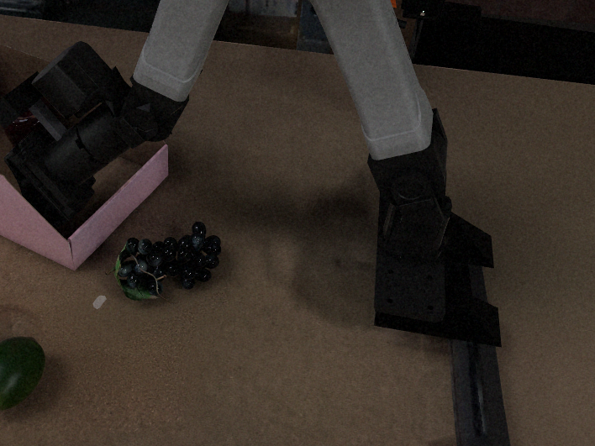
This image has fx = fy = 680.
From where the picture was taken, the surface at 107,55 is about 113 cm away.
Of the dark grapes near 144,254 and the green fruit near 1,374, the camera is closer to the green fruit.
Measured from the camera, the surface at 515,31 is 137 cm away.
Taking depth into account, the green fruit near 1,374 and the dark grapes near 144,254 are 20 cm apart.
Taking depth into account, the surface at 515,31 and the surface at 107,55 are 78 cm apart.
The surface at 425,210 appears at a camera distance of 67 cm.
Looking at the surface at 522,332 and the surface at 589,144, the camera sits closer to the surface at 522,332.
